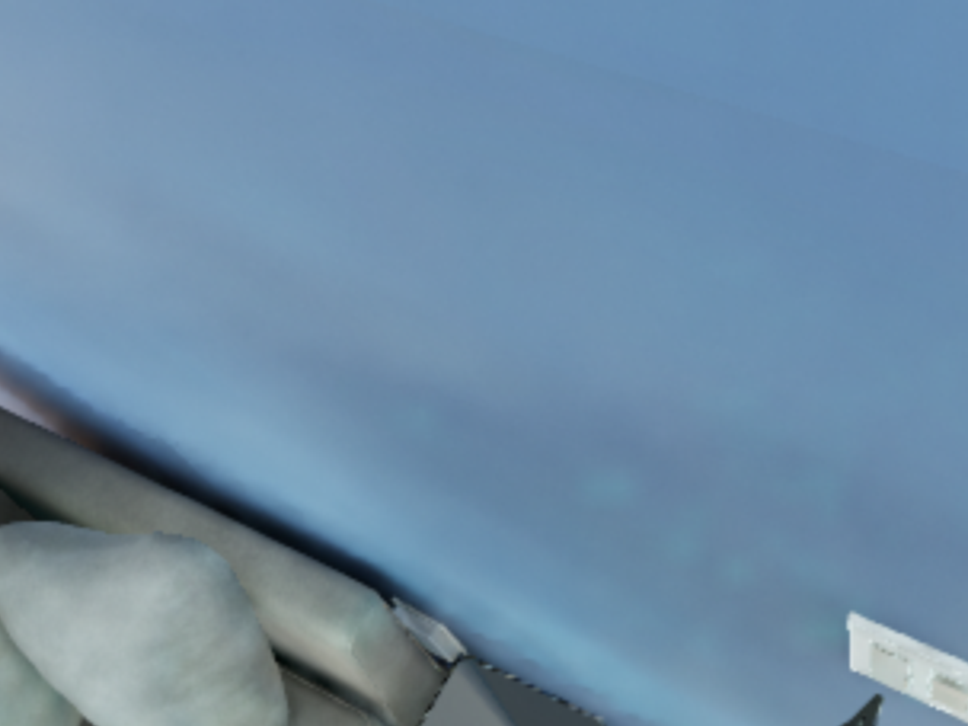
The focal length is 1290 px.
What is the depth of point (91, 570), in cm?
163.0
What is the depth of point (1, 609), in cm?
164.4
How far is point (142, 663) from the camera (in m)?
1.623
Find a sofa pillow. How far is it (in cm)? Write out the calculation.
Position in the image: (167, 670)
Edges: (78, 709), (220, 554)
Span in pixels = sqrt((220 - 78)**2 + (709 - 554)**2) = 210 px
Real span ~ 27.1 cm
Depth = focal length * real span / span in pixels = 1290 * 27.1 / 210 = 166.5 cm
